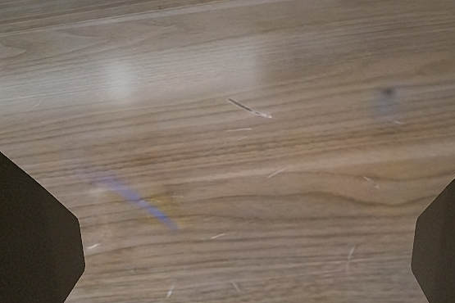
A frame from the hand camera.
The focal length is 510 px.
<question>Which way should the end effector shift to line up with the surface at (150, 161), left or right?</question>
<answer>left</answer>
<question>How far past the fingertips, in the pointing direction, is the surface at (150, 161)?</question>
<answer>25.0cm</answer>
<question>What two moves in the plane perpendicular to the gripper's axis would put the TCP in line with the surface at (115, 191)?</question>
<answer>left by 9.8cm, down by 7.8cm</answer>
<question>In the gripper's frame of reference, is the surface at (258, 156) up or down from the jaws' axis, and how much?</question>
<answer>down by 5.7cm</answer>
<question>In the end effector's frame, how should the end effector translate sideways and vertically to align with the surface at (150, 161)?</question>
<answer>left by 7.6cm, down by 6.2cm</answer>
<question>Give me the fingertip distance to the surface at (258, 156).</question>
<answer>25.1cm</answer>
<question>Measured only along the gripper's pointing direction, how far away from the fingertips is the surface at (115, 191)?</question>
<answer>23.3cm</answer>
